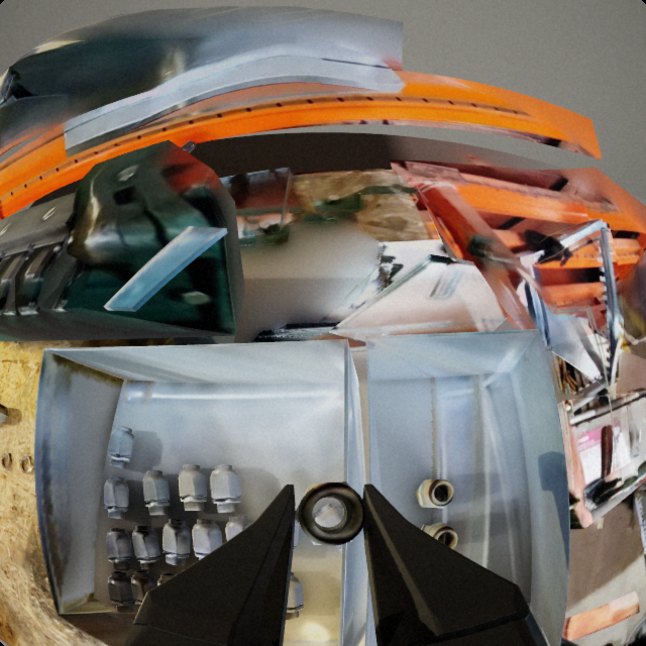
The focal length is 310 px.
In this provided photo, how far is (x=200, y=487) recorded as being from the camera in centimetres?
24.0

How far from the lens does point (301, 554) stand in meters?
0.225

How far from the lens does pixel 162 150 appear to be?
16.4cm

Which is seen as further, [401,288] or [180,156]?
[401,288]

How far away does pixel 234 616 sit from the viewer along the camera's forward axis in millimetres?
35

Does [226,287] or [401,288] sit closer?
[226,287]

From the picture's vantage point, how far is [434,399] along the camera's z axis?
0.986ft

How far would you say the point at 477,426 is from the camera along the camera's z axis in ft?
0.925

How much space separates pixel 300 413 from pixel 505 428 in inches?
8.50

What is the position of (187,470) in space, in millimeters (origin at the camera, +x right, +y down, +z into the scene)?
(-123, 134, 243)

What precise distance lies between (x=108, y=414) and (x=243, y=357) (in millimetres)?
203

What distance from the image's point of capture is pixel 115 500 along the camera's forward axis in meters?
0.222

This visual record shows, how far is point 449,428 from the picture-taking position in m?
0.283

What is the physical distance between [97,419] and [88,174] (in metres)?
0.243

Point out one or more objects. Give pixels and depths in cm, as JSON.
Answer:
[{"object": "assembled bushing", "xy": [190, 474], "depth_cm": 24.1}, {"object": "long segmented machine", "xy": [166, 209], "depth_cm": 14.9}]

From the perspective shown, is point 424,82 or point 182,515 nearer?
point 182,515

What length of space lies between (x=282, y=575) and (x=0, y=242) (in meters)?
0.287

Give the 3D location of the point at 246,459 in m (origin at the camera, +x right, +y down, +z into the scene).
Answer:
(-0.073, 0.130, 0.273)
